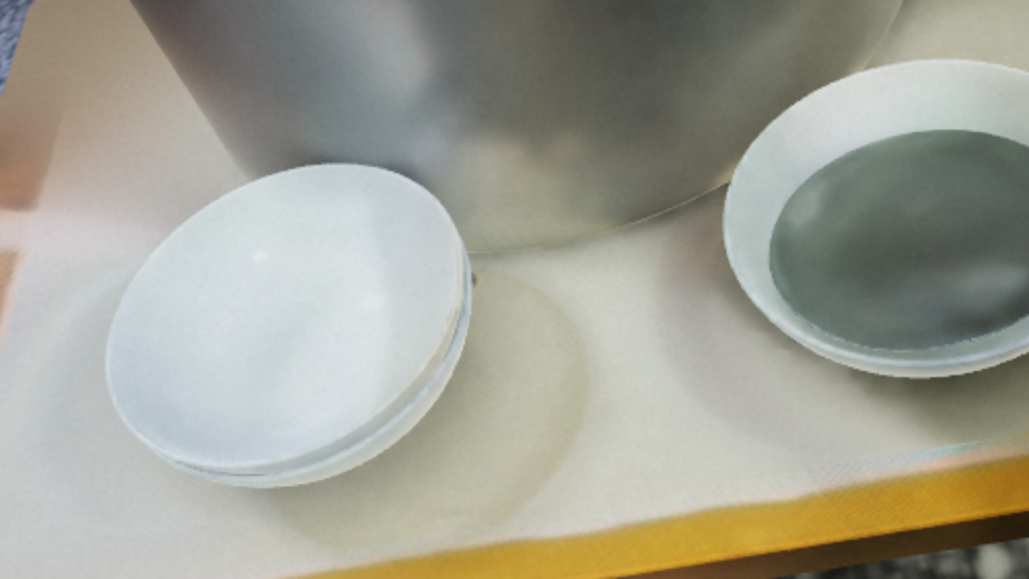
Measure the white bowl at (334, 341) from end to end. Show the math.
Actual size ≈ 17.3 cm
Edges: (127, 427), (448, 213)
Size in pixels = √((448 − 127)² + (427 − 213)²) = 386 px
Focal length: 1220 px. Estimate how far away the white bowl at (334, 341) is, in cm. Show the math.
Distance from the camera = focal length × actual size / size in pixels = 1220 × 17.3 / 386 = 54.7 cm
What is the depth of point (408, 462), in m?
0.575
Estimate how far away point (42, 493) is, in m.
0.613
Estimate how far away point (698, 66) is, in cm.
55.8
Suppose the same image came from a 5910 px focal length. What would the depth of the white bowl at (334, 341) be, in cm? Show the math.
Distance from the camera = focal length × actual size / size in pixels = 5910 × 17.3 / 386 = 264.9 cm
